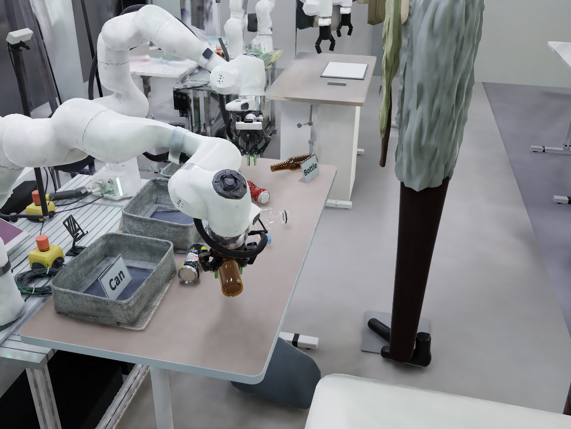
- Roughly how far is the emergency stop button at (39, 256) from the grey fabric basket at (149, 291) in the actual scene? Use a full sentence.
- As the crow flies, the emergency stop button at (39, 256) to the grey fabric basket at (149, 291) is 0.57 metres.
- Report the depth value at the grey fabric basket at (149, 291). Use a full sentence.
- The camera is separated from the grey fabric basket at (149, 291) by 1.47 metres.
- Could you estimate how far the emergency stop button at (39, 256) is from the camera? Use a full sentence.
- The z-distance from the camera to the emergency stop button at (39, 256) is 1.85 metres.
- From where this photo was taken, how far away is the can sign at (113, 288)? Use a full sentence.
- Seen from the camera, the can sign at (113, 288) lies at a depth of 1.50 metres.
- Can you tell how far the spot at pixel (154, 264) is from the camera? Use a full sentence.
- From the viewpoint of this photo, the spot at pixel (154, 264) is 1.64 metres away.
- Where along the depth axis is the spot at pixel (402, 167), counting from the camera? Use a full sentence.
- The spot at pixel (402, 167) appears at a camera distance of 2.10 metres.
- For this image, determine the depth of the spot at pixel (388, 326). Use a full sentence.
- The spot at pixel (388, 326) sits 2.78 metres from the camera.
